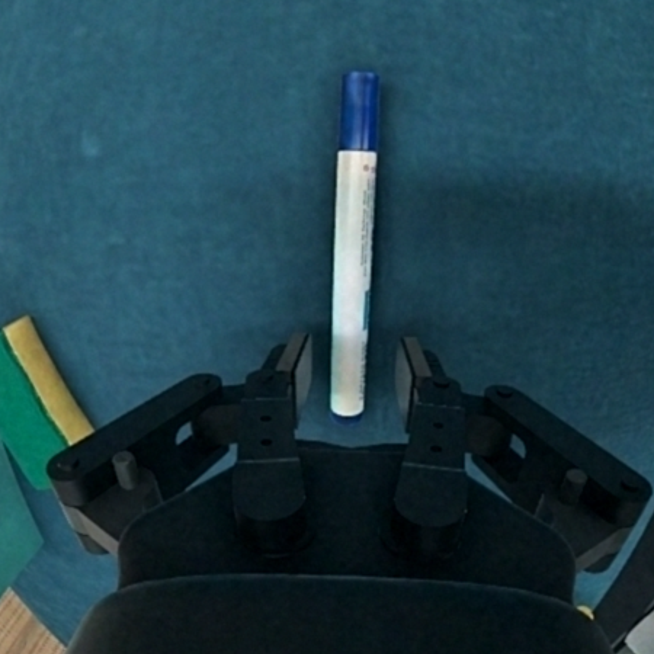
Q: Distance of the spot at pixel [590, 116] from the lens? Use a full sentence.
A: Seen from the camera, the spot at pixel [590, 116] lies at a depth of 12.6 centimetres.
Q: Estimate the camera's range to the spot at pixel [252, 178]. Use a full sentence.
A: The depth at the spot at pixel [252, 178] is 15.0 centimetres.
Q: Say how far the spot at pixel [6, 225] is from the spot at pixel [186, 183]. Use a full sentence.
A: Going straight from the spot at pixel [6, 225] to the spot at pixel [186, 183] covers 12.2 centimetres.
Q: Where along the depth axis is the spot at pixel [6, 225], counting from the camera? Use a full sentence.
A: The spot at pixel [6, 225] sits 16.7 centimetres from the camera.
Q: So how far away from us is the spot at pixel [39, 464] in this picture? Use a full sentence.
A: The z-distance from the camera to the spot at pixel [39, 464] is 18.8 centimetres.
